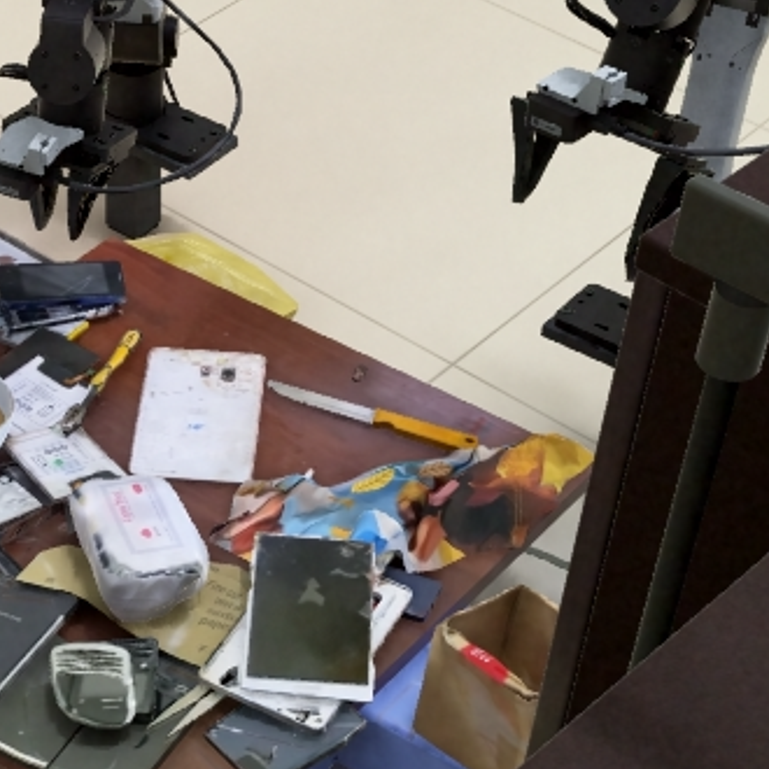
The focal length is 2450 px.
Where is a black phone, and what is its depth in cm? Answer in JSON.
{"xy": [89, 283], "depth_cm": 226.1}
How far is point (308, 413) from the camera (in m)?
2.159
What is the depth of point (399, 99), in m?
2.798
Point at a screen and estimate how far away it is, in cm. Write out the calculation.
Position in the image: (294, 646)
Edge pixels: (247, 612), (372, 621)
Size in the image = √((372 − 247)² + (621 − 612)²) = 125 px
Real size ≈ 9.9 cm
Distance from the camera = focal length × real size ÷ size in the image = 2450 × 9.9 ÷ 125 = 194.0 cm
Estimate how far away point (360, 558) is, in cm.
197.4
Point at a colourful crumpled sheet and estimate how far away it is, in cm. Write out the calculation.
Position in the image: (471, 481)
Edge pixels: (214, 543), (561, 489)
Size in the image = √((561 − 214)² + (543 − 489)²) = 351 px
Real size ≈ 30.2 cm
Distance from the camera = focal length × real size ÷ size in the image = 2450 × 30.2 ÷ 351 = 210.8 cm
